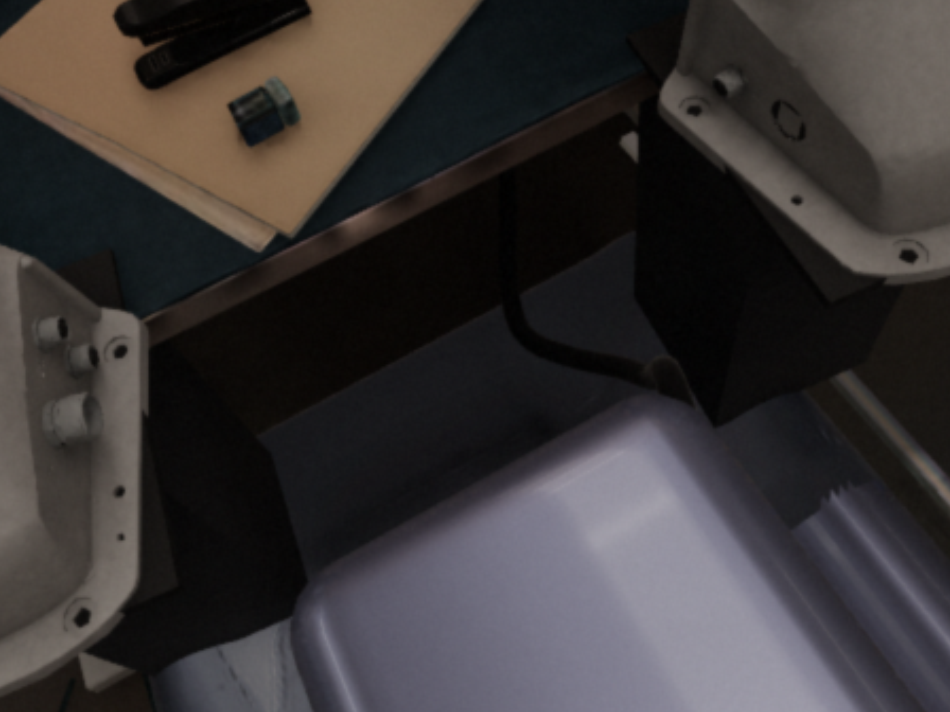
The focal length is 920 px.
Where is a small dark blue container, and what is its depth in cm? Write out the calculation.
Location: (244, 109)
Endpoints: (244, 95), (267, 137)
Size in the image = √((267 - 244)² + (137 - 95)²) = 48 px
Actual size ≈ 2.9 cm
Depth = focal length × actual size / size in the image = 920 × 2.9 / 48 = 55.6 cm
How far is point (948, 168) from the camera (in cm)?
41.1
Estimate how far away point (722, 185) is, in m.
0.542
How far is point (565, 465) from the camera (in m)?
0.392
